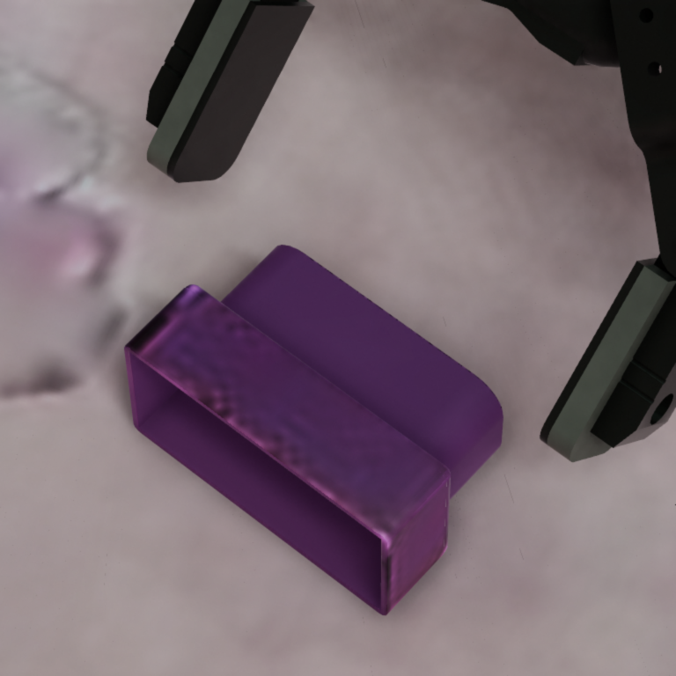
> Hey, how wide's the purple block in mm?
65mm
